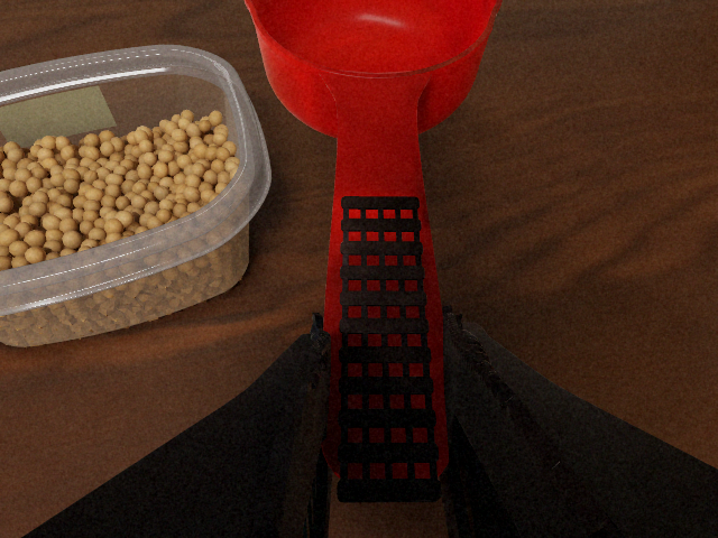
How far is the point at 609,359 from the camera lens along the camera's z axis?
0.775 feet

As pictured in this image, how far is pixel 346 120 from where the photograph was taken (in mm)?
114

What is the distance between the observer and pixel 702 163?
0.30 m

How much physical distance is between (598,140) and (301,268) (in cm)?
19.3

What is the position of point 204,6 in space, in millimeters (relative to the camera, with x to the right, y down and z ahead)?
(-116, -197, 392)

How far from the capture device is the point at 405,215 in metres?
0.10

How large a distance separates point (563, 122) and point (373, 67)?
197 millimetres

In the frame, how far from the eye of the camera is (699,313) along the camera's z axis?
0.25 metres

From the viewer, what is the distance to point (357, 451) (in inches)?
3.14

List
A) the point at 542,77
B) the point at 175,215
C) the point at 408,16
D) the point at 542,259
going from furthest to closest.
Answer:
the point at 542,77 → the point at 542,259 → the point at 175,215 → the point at 408,16

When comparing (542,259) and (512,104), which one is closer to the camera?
(542,259)

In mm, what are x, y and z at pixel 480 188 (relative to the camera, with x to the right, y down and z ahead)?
(68, -45, 292)

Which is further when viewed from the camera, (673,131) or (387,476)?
(673,131)

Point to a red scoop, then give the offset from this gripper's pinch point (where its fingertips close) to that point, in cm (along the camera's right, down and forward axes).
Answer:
(350,52), offset (-0.7, -8.8, 6.4)

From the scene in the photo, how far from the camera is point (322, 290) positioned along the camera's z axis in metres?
0.26

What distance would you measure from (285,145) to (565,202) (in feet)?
0.54

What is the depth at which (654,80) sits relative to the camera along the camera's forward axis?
0.34m

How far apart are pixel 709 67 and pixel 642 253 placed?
172 mm
